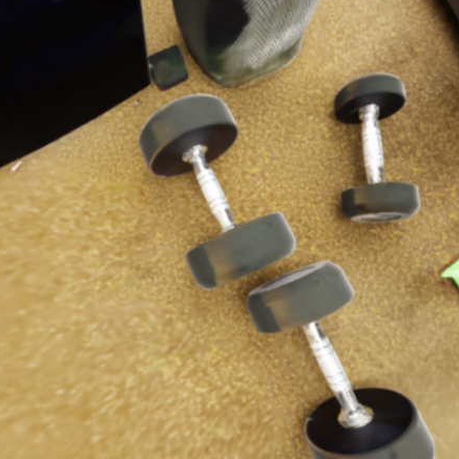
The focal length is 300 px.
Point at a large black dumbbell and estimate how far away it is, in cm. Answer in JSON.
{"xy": [212, 128], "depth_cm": 45.6}
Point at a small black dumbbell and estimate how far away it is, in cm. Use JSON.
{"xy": [377, 101], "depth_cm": 51.9}
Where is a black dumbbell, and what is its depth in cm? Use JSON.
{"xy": [287, 294], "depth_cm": 39.4}
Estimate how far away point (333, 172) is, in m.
0.574
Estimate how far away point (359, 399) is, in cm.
45.3
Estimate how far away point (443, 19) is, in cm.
63.2
